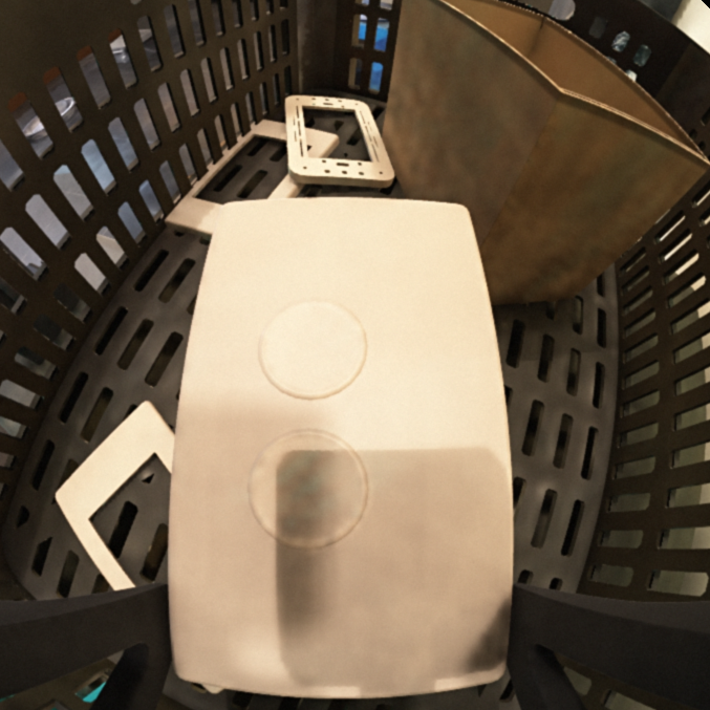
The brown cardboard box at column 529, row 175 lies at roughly 9.9 cm from the camera.
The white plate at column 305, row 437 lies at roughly 6.7 cm from the camera.
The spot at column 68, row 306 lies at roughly 51.8 cm from the camera.
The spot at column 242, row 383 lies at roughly 7.1 cm from the camera.
